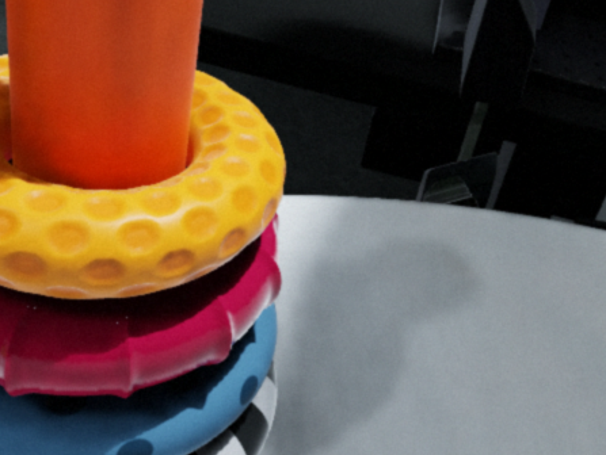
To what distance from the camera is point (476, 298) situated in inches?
13.16

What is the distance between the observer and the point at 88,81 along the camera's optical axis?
0.18 m

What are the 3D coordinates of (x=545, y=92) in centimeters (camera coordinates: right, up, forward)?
(16.8, 9.4, 55.2)

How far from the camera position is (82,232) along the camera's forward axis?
0.579 feet

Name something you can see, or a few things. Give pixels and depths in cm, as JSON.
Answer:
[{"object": "yellow ring", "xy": [16, 215], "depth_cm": 17.6}]

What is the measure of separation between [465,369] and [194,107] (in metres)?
0.15

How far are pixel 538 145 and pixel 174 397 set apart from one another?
0.39 metres

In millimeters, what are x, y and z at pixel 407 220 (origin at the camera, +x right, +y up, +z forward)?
(48, 3, 370)

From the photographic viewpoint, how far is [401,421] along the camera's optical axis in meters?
0.28

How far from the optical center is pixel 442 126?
1.12 meters

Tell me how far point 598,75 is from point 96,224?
1.545 feet

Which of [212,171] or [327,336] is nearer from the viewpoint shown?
[212,171]

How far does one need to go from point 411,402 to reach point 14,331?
14.4 centimetres

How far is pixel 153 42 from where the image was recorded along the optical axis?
176 millimetres

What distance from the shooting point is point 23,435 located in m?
0.20

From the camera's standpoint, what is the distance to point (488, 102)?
1.616 ft
